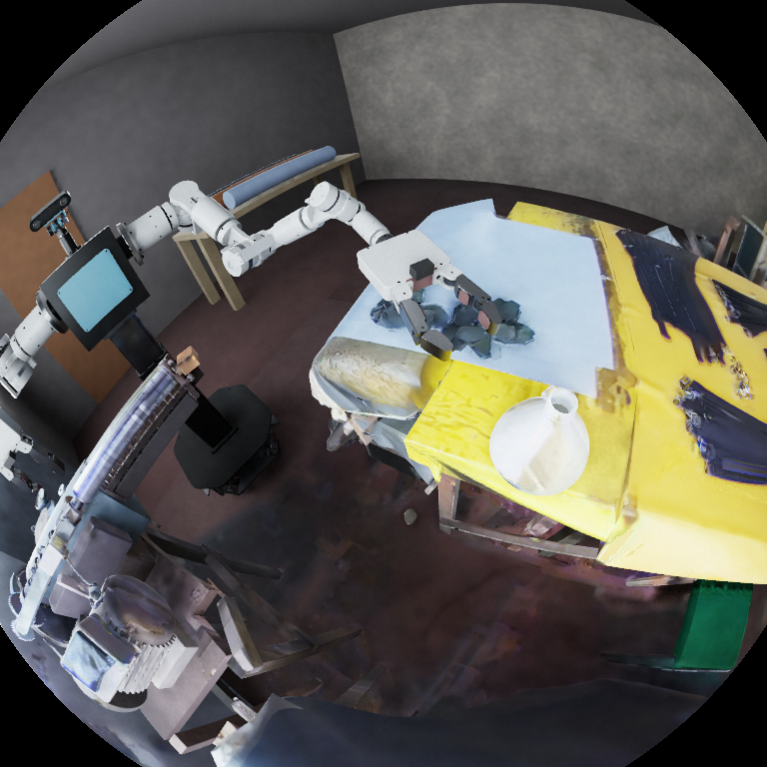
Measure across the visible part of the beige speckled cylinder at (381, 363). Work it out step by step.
Actual size: about 11.9 cm
Opposite edges: (374, 398), (386, 345)
Size in the image = sqrt((386 - 374)^2 + (398 - 345)^2) = 54 px
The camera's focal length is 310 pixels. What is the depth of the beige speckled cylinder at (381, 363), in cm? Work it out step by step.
Depth = focal length * actual size / size in the image = 310 * 11.9 / 54 = 68.3 cm
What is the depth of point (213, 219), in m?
0.731
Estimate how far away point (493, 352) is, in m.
0.596
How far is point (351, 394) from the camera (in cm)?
74.4
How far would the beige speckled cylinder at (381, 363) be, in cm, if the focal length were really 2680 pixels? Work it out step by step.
Depth = focal length * actual size / size in the image = 2680 * 11.9 / 54 = 590.6 cm
